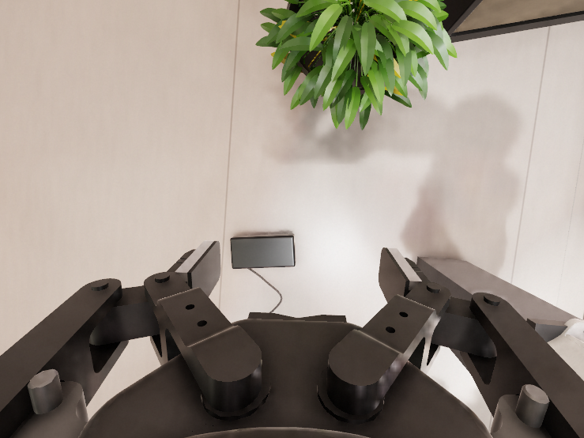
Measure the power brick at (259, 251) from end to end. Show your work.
Actual size ≈ 18.1 cm
Opposite edges: (230, 252), (295, 250)
Size in the image = √((295 - 230)² + (252 - 250)²) = 65 px
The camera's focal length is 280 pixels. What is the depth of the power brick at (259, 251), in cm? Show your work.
Distance from the camera = focal length · actual size / size in the image = 280 · 18.1 / 65 = 78.0 cm
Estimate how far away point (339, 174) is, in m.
0.808
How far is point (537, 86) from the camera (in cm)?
78.1
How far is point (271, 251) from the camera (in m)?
0.788
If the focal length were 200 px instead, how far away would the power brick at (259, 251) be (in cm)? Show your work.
Distance from the camera = focal length · actual size / size in the image = 200 · 18.1 / 65 = 55.7 cm
